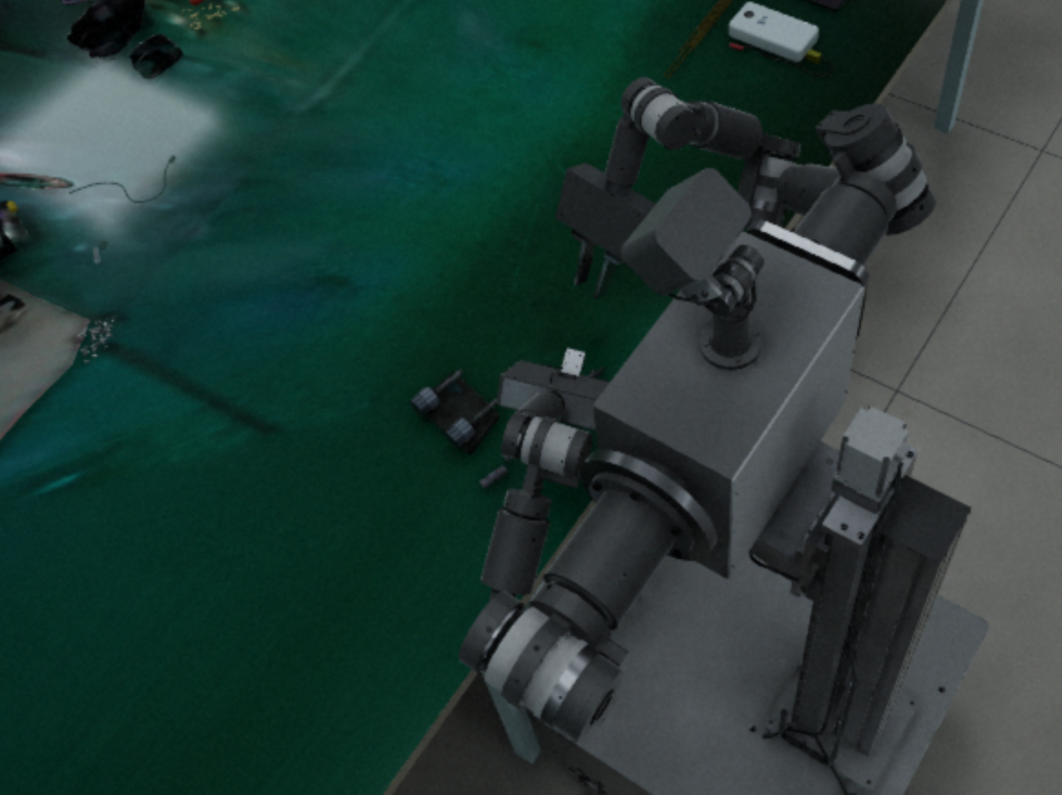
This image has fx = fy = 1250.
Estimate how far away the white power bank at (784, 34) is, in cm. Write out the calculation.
Physical size ≈ 15.5 cm
Opposite edges: (735, 16), (813, 46)
Size in the image = √((813 − 735)² + (46 − 16)²) = 84 px
Depth = focal length × physical size ÷ size in the image = 1250 × 15.5 ÷ 84 = 230.7 cm
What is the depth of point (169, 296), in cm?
206.8
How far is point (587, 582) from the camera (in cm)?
126.8
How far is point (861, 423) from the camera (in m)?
1.325
